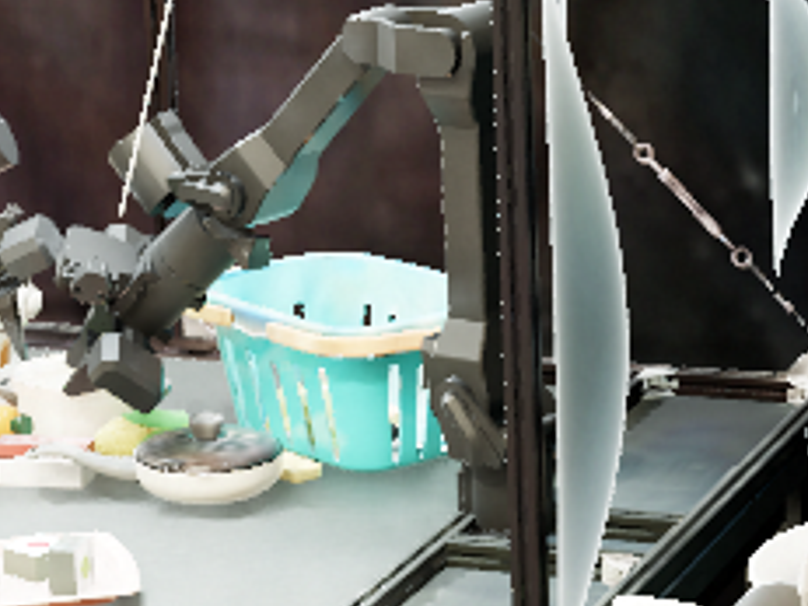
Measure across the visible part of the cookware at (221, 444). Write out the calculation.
Physical span ≈ 11.5 cm
Opposite edges: (137, 444), (283, 444)
Apparent span = 283 - 137 = 146 px
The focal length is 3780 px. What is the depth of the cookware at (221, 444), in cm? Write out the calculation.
Distance = focal length * physical span / apparent span = 3780 * 11.5 / 146 = 297.7 cm
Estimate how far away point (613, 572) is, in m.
2.722
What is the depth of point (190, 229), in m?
2.968
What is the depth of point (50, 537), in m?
2.809
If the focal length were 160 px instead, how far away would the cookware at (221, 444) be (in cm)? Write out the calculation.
Distance = focal length * physical span / apparent span = 160 * 11.5 / 146 = 12.6 cm
